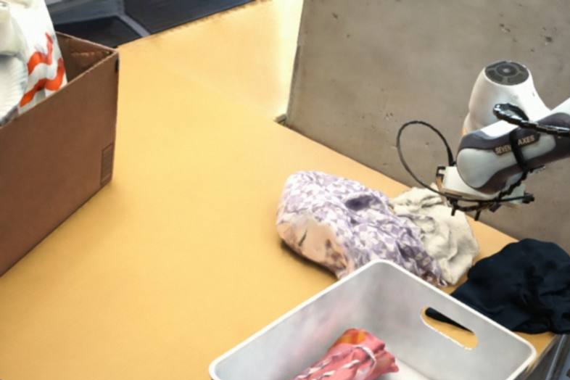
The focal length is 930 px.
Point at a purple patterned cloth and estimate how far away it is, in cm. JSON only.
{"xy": [320, 204], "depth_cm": 159.5}
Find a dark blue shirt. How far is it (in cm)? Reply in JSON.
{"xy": [507, 283], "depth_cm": 161.7}
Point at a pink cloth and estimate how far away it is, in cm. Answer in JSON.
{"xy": [334, 369], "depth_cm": 132.9}
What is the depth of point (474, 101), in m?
1.472
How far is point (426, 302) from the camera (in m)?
1.409
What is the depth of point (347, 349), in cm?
135.7
